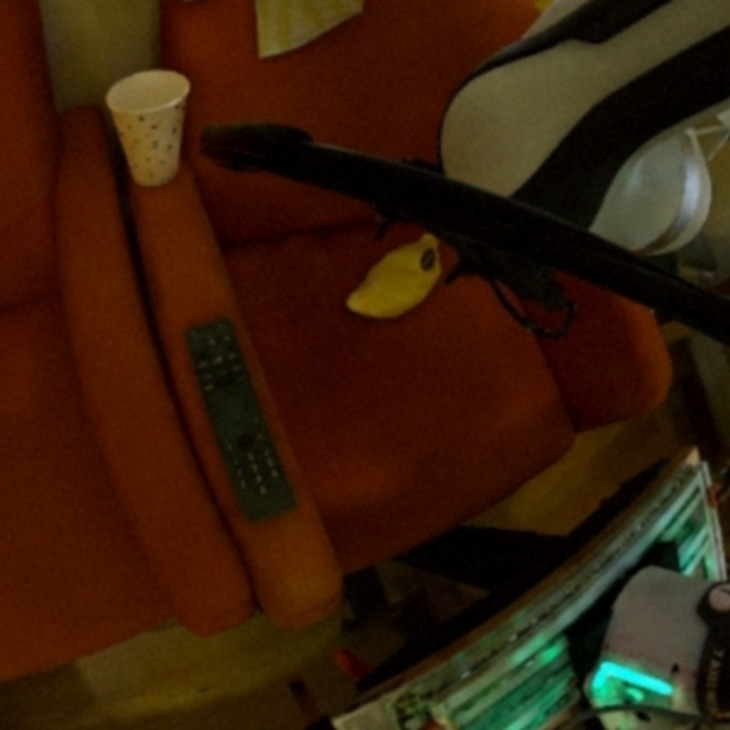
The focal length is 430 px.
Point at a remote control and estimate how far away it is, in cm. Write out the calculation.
Position in the image: (246, 438)
Edges: (212, 429), (262, 411)
Size in the image = √((262 − 212)² + (429 − 411)²) = 53 px
Physical size ≈ 4.5 cm
Distance from the camera = focal length × physical size ÷ size in the image = 430 × 4.5 ÷ 53 = 36.5 cm
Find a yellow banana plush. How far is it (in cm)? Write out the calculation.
Position in the image: (400, 273)
Edges: (380, 260), (420, 301)
Size in the image = √((420 − 380)² + (301 − 260)²) = 57 px
Physical size ≈ 9.0 cm
Distance from the camera = focal length × physical size ÷ size in the image = 430 × 9.0 ÷ 57 = 67.9 cm
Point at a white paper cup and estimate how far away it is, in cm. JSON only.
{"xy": [154, 149], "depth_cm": 37.3}
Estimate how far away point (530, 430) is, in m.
0.698
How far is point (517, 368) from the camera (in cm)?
72.6
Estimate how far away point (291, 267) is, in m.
0.649
